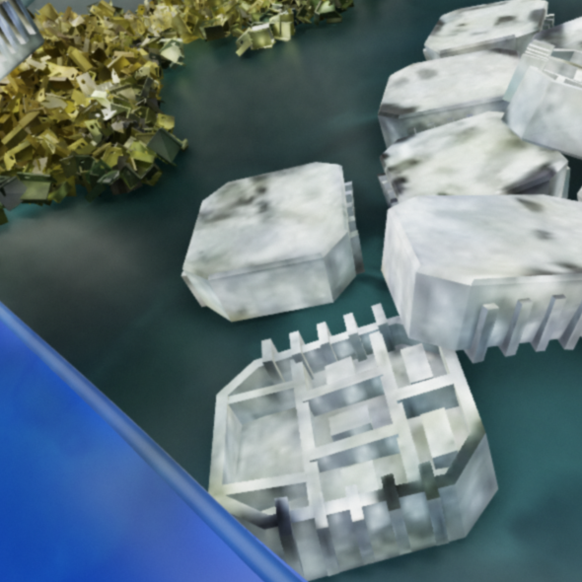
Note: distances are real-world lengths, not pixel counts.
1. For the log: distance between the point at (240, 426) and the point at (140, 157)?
About 0.142 m
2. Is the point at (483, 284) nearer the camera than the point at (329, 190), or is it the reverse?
The point at (483, 284)
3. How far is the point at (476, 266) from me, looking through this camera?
About 0.101 m
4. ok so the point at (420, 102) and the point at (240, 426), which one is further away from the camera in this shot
The point at (420, 102)
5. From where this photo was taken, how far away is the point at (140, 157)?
About 0.230 m
